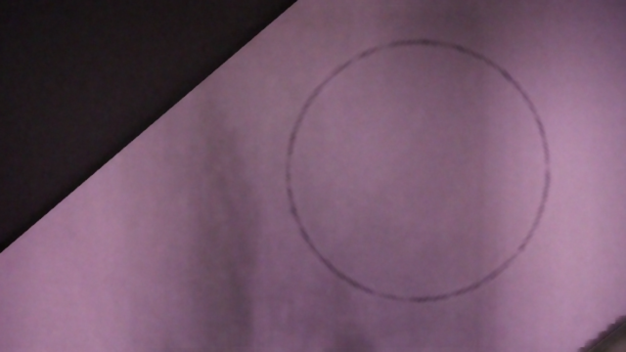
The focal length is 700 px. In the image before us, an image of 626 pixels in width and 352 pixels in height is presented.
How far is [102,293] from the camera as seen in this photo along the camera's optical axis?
17.1cm

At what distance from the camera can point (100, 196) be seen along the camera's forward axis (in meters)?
0.169

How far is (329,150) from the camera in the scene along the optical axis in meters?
0.167

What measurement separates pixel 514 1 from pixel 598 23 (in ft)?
0.066

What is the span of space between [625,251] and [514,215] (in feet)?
0.092

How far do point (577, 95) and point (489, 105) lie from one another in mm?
21

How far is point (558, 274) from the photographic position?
16.8 centimetres

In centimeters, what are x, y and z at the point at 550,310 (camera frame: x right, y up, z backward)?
(5.8, -3.3, -16.9)

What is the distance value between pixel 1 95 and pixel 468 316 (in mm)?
128

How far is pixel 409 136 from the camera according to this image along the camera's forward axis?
166mm

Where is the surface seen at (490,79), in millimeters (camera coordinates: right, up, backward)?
(42, 23, -164)

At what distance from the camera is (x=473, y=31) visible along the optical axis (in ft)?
0.536

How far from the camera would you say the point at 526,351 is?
17.0 cm

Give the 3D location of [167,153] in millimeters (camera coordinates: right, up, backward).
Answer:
(-35, 6, -167)

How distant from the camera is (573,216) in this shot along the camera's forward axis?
6.57 inches

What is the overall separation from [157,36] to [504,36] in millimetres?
84

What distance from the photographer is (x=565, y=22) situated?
16.3 cm
